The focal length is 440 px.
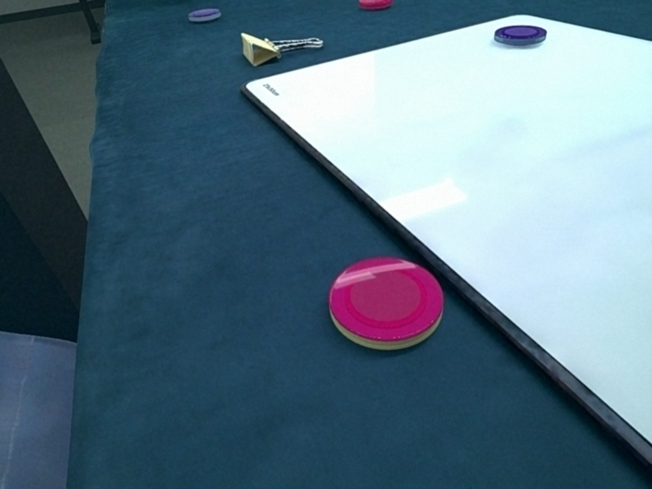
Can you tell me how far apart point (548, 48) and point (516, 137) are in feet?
0.404

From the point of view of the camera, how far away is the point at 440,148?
18.2cm

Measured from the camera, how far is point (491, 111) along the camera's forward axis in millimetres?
205

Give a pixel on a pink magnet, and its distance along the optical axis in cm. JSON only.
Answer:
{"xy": [388, 312], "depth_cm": 11.2}

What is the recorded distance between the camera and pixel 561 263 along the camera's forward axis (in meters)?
0.124

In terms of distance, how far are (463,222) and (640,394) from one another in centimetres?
6.7

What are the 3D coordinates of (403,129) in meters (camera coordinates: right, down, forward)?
(0.035, -0.052, 0.198)

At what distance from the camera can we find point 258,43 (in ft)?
0.980

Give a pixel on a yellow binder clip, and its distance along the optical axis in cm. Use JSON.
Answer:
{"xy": [269, 51], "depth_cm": 30.9}

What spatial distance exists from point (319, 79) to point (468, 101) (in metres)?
0.088

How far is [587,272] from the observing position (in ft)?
0.397

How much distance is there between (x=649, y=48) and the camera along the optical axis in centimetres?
25.1

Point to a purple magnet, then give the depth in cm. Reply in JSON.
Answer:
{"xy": [537, 35], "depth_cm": 26.5}

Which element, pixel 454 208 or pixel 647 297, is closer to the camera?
pixel 647 297

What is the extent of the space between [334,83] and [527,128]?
110 millimetres

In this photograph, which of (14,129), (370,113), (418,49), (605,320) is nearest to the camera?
(605,320)

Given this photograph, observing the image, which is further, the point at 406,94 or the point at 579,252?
the point at 406,94

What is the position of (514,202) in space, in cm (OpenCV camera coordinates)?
(6.4, -1.4, 14.9)

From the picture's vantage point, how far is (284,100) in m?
0.238

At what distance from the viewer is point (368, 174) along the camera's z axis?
17.1 centimetres
